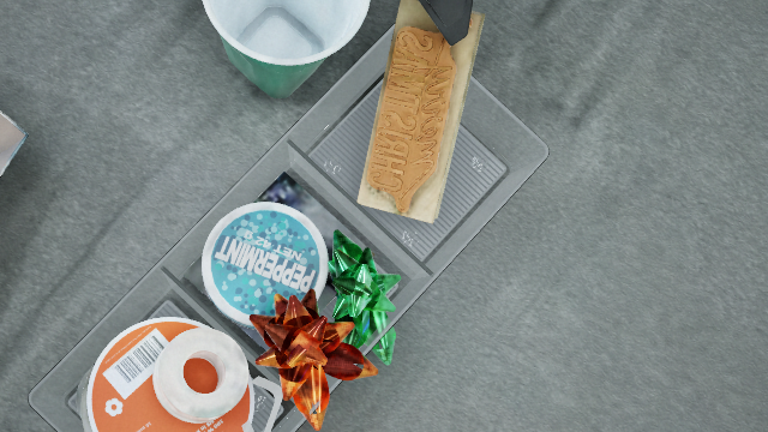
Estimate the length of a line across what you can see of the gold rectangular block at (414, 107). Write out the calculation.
Real size ≈ 5.3 cm
Edge pixels: (379, 99), (460, 119)
Size in the image = √((460 - 379)² + (119 - 99)²) = 83 px
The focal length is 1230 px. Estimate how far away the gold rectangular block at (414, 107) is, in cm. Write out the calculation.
Distance from the camera = focal length × real size / size in the image = 1230 × 5.3 / 83 = 78.5 cm
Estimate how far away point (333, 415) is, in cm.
78.6
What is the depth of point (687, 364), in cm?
82.0
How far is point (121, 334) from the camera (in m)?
0.730
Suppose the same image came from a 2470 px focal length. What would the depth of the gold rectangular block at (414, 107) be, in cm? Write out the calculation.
Distance from the camera = focal length × real size / size in the image = 2470 × 5.3 / 83 = 157.7 cm
